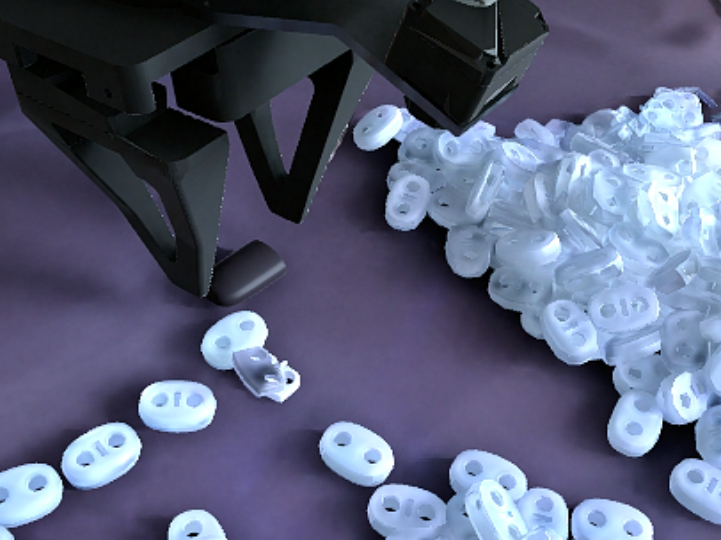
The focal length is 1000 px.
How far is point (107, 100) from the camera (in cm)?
24.1
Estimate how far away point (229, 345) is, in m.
0.314
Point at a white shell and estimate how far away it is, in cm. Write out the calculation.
Position in the image: (702, 482)
Endpoints: (697, 514), (719, 470)
Apparent size = √((719 - 697)² + (514 - 470)²) = 49 px
Real size ≈ 1.5 cm
Distance from the camera = focal length × real size / apparent size = 1000 × 1.5 / 49 = 30.6 cm
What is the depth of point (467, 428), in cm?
30.8
